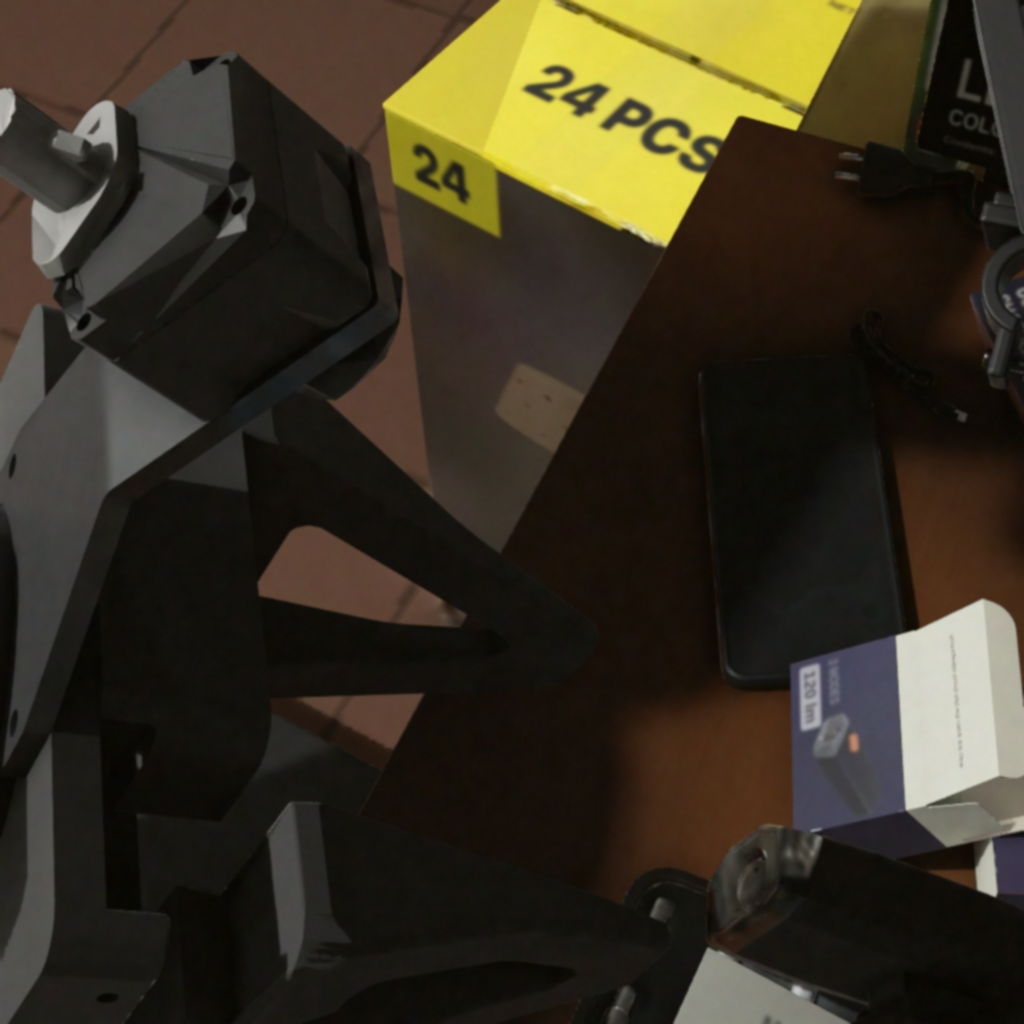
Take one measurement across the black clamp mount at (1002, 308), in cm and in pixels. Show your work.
True span: about 4.7 cm
Edges: (1001, 192), (1004, 388)
Apparent span = sqrt((1004 - 1001)^2 + (388 - 192)^2) = 196 px
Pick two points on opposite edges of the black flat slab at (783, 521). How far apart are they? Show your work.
True span: about 7.7 cm
Edges: (710, 528), (888, 513)
Apparent span = sqrt((888 - 710)^2 + (528 - 513)^2) = 179 px
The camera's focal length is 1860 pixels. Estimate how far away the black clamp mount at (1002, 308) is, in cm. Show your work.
Distance = focal length * true span / apparent span = 1860 * 4.7 / 196 = 44.6 cm
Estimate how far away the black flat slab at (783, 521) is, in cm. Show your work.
Distance = focal length * true span / apparent span = 1860 * 7.7 / 179 = 80.0 cm
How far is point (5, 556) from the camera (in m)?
0.234
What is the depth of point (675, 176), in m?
1.314
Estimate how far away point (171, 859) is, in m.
1.376
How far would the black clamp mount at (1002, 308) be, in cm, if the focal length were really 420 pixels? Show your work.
Distance = focal length * true span / apparent span = 420 * 4.7 / 196 = 10.1 cm
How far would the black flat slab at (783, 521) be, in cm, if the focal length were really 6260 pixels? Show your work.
Distance = focal length * true span / apparent span = 6260 * 7.7 / 179 = 269.3 cm
